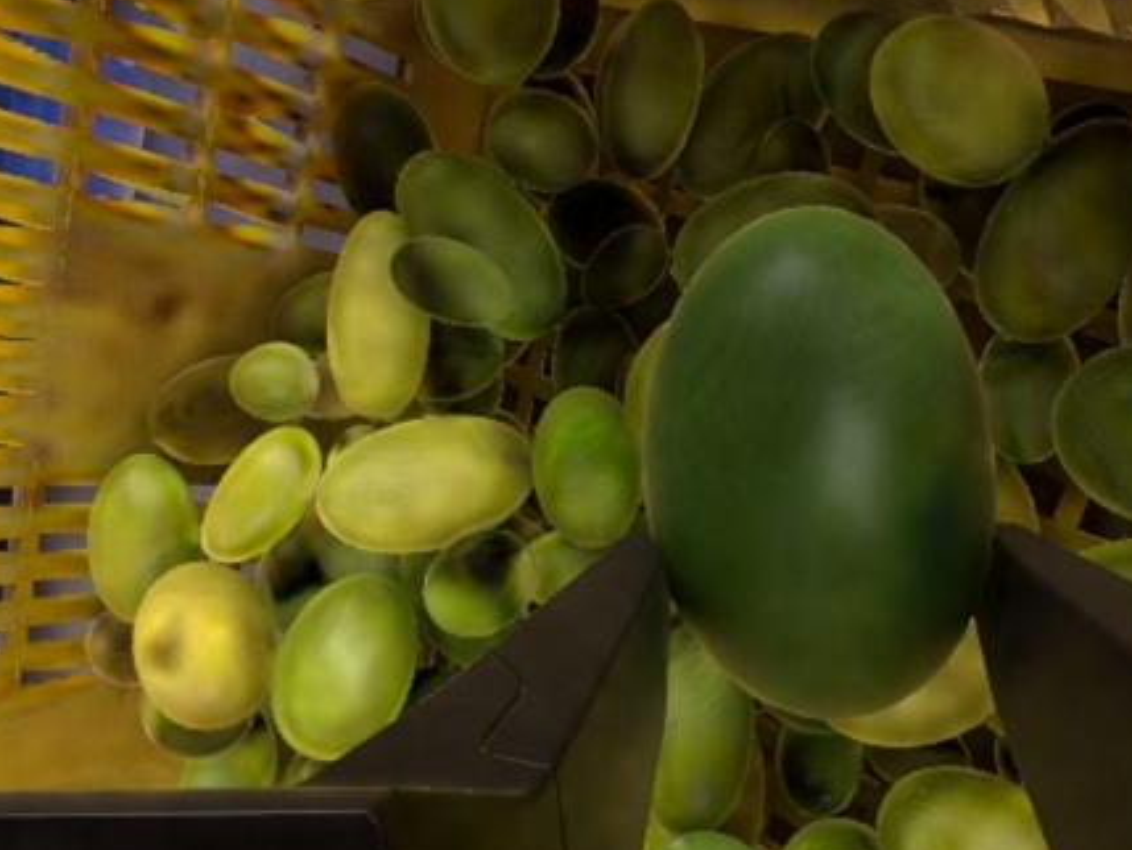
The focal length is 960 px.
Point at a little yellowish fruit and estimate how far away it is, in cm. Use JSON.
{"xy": [199, 682], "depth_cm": 26.4}
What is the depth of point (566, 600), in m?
0.09
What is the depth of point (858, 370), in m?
0.08
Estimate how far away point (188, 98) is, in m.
0.52
